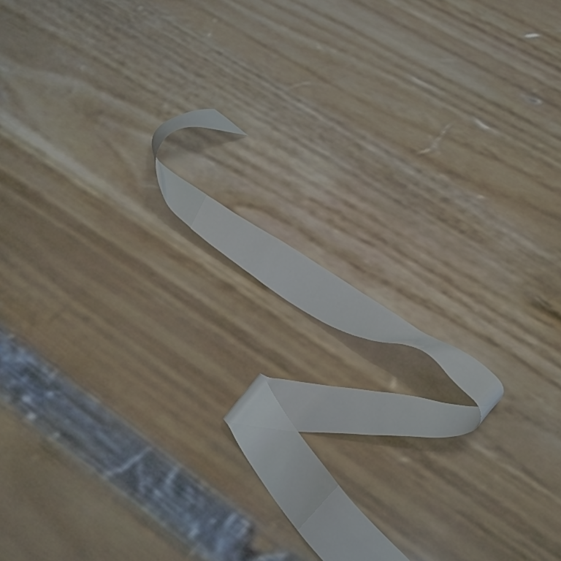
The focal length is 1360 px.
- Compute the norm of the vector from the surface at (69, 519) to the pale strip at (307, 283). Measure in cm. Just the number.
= 11.8
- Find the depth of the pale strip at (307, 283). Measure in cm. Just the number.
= 48.0
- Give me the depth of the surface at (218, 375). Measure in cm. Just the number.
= 46.0
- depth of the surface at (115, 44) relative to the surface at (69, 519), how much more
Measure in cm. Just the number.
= 12.2
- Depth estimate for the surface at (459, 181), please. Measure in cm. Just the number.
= 50.7
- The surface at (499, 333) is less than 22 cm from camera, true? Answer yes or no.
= no
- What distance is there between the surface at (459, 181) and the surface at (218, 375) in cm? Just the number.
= 12.1
